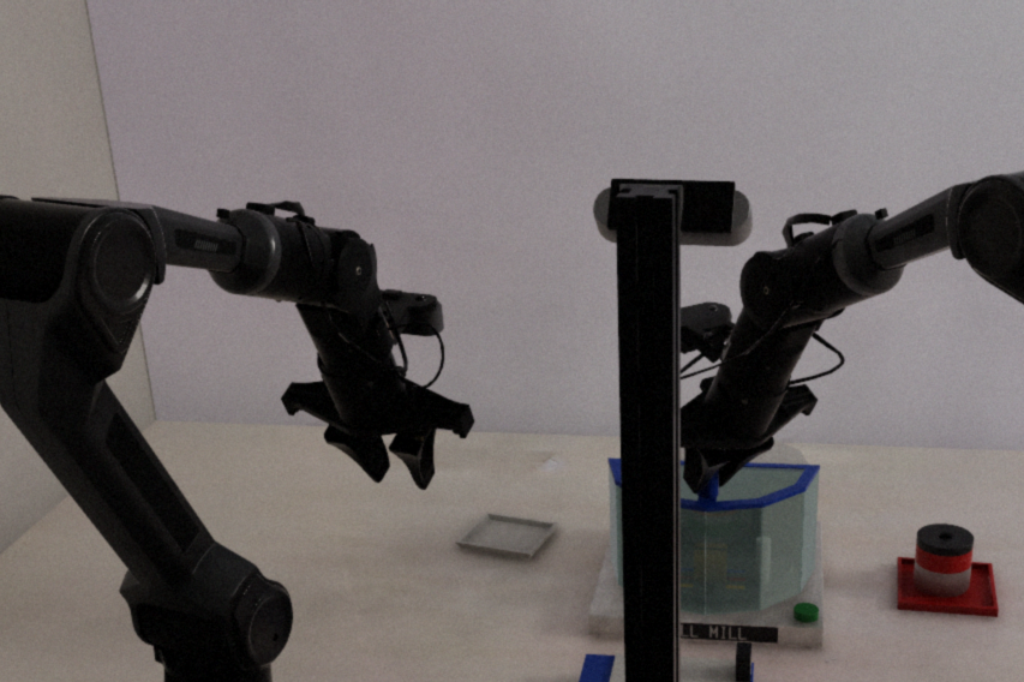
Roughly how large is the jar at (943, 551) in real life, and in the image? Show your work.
Real span ≈ 7.1 cm
Opposite edges: (940, 596), (946, 523)
Span in pixels = √((946 - 940)² + (596 - 523)²) = 73 px
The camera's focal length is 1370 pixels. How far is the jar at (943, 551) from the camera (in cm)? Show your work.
Depth = focal length · real span / span in pixels = 1370 · 7.1 / 73 = 133.2 cm
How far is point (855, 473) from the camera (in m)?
1.54
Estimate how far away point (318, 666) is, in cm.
120.1
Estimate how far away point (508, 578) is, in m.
1.34
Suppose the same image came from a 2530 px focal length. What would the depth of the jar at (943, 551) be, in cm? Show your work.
Depth = focal length · real span / span in pixels = 2530 · 7.1 / 73 = 246.1 cm
